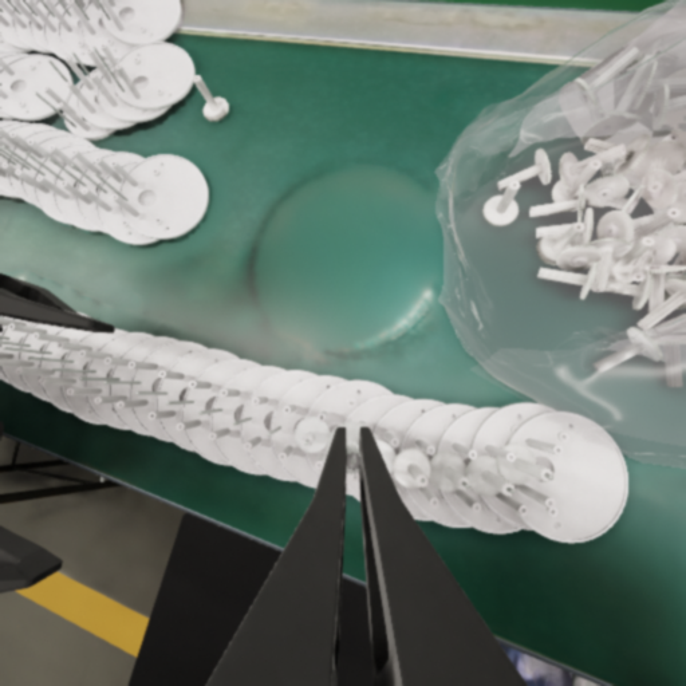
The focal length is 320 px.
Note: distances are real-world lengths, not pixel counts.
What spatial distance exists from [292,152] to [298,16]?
11.8 centimetres

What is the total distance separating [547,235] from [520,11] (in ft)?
0.558

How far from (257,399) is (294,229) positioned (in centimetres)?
12.3

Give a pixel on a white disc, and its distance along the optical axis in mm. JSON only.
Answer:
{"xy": [339, 407], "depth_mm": 193}

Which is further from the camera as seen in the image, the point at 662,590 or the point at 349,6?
the point at 349,6

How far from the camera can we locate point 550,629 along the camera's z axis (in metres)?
0.167

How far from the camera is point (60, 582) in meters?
0.987

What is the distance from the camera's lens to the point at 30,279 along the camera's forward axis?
0.841 ft

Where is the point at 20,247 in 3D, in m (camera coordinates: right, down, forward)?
(-0.263, -0.078, 0.263)

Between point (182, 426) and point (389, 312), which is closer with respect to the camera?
point (182, 426)

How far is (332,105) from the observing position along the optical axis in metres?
0.239

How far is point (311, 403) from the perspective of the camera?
0.196 metres

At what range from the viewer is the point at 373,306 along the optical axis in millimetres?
209

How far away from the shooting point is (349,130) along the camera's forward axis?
0.765 ft

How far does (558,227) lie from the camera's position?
18.9 centimetres

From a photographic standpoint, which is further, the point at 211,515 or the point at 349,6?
the point at 349,6

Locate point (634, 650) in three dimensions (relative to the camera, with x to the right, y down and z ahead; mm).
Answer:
(145, 153, 160)

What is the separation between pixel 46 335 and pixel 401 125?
0.918ft
